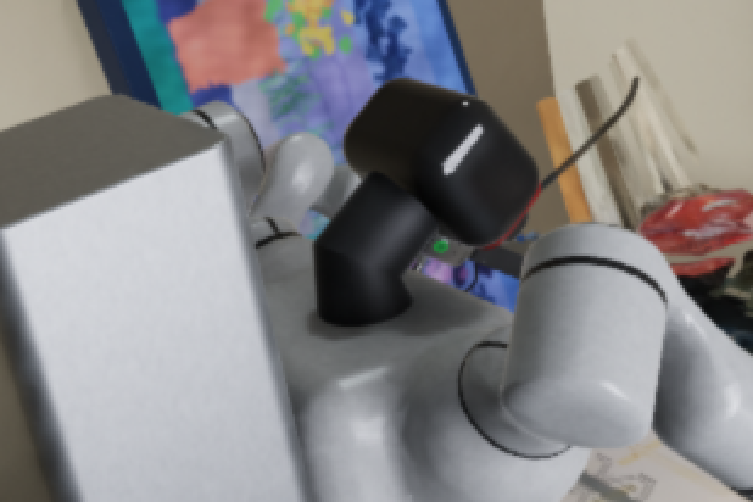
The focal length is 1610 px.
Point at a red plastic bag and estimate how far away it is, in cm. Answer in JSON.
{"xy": [673, 227], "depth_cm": 191.0}
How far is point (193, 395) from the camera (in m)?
0.93
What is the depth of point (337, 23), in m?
1.79
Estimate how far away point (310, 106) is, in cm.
177.4
